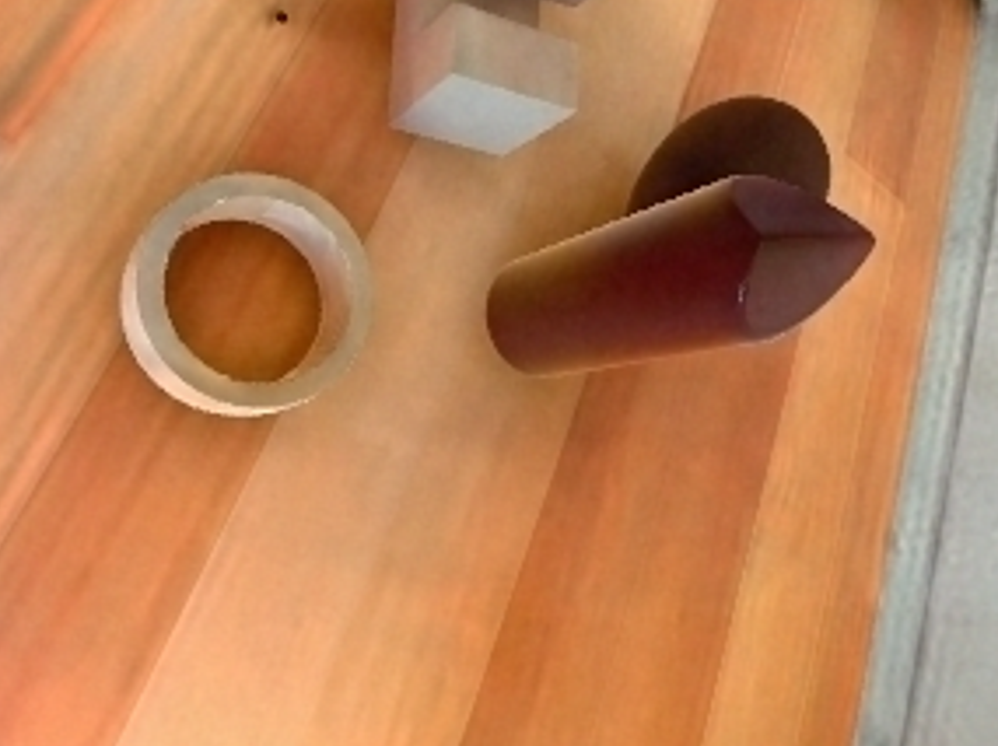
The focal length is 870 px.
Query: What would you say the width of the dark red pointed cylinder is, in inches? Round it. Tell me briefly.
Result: roughly 1 in
